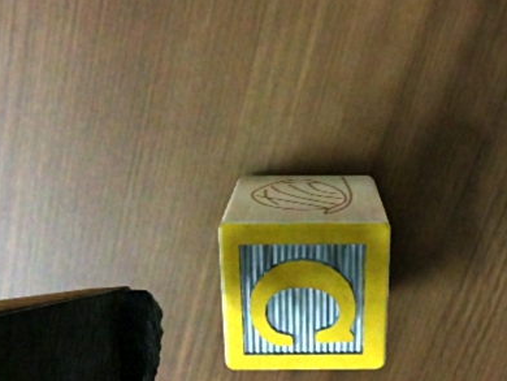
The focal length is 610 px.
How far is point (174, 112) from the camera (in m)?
0.127
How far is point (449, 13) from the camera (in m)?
0.122
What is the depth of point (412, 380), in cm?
14.9
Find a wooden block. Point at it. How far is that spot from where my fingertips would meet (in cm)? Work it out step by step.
Where the fingertips would meet: at (333, 335), depth ~ 9.4 cm
Wooden block: at (273, 232), depth ~ 10.4 cm
Ahead = object depth - fingertip depth = 10.4 - 9.4 = 1.0 cm
Right of the fingertips ~ -1.0 cm
Down from the fingertips ~ -1.5 cm
Total distance = sqrt(ahead**2 + right**2 + down**2) = sqrt(1.0**2 + (-1.0)**2 + (-1.5)**2) = 2.1 cm
